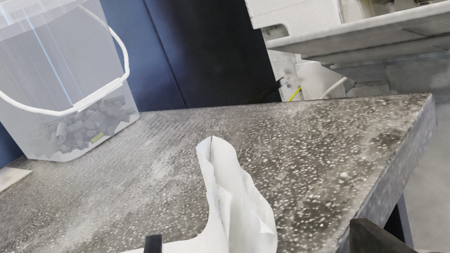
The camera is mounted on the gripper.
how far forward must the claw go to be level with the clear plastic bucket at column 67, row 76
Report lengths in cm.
36.2 centimetres
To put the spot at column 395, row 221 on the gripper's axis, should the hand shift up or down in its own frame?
down
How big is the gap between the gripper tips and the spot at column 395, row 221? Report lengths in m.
0.273 metres
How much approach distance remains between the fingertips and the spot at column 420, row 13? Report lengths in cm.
14.8 centimetres
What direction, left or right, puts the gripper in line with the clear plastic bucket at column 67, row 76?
left
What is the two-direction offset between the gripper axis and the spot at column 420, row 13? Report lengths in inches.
6.8 inches right, 4.9 inches up
